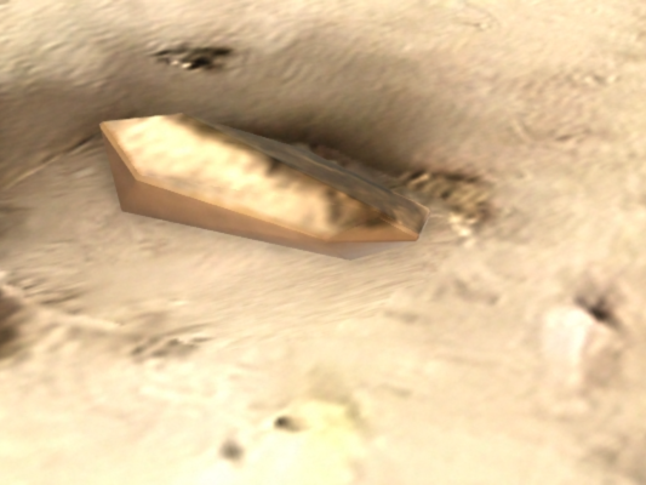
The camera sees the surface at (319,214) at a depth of 75.3 cm.
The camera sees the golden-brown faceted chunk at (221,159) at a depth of 78.6 cm.
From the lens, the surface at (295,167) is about 78.0 cm away.
